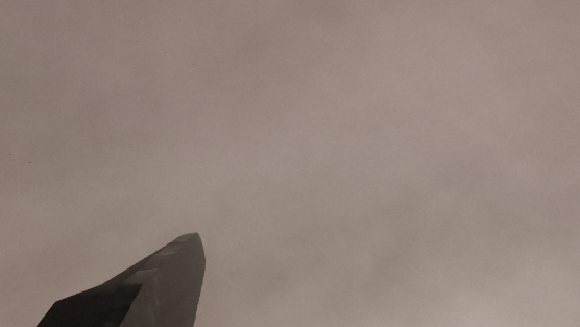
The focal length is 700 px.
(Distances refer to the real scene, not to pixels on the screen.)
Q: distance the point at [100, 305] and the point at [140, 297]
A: 0.6 centimetres
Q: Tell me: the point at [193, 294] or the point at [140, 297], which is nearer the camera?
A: the point at [140, 297]
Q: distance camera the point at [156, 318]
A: 11.0 centimetres
